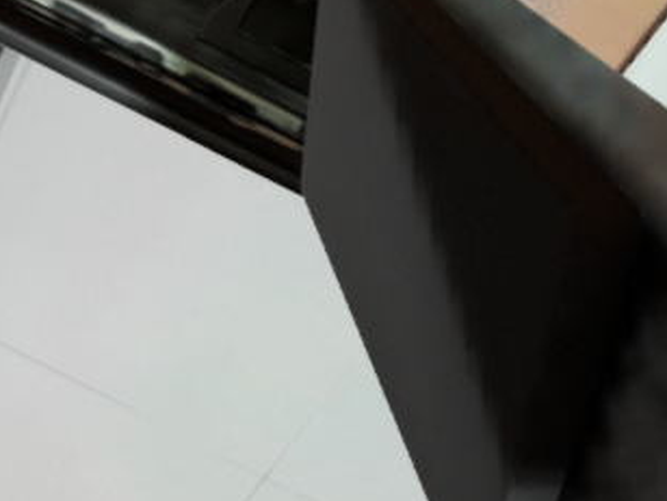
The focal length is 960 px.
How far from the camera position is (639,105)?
56 millimetres

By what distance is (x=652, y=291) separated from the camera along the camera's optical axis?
0.047 m

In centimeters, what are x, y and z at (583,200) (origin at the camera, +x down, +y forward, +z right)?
(-0.2, 4.8, 1.1)

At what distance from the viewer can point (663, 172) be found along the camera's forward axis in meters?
0.049

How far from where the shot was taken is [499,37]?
0.208 ft

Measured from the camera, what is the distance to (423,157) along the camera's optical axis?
0.066 metres

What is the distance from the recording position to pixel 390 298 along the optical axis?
74 millimetres

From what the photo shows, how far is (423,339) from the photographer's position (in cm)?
6.8

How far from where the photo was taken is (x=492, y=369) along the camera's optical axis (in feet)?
0.188

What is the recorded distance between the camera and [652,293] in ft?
0.156
